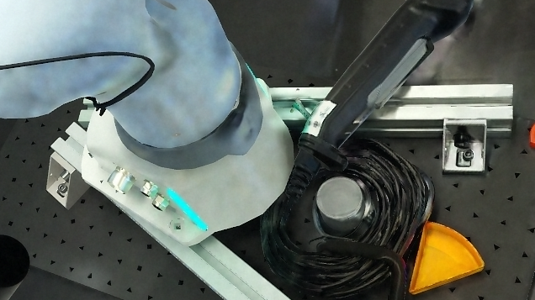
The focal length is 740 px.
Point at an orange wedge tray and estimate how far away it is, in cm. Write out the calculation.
Pixel: (443, 266)
Endpoints: (416, 256), (479, 271)
Apparent size = √((479 - 416)² + (271 - 256)²) = 65 px
Real size ≈ 5.6 cm
Distance from the camera = focal length · real size / apparent size = 740 · 5.6 / 65 = 63.8 cm
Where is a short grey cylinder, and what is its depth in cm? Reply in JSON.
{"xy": [331, 206], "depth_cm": 67.8}
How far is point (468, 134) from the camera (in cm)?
70.6
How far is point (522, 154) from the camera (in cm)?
71.1
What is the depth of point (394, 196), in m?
0.688
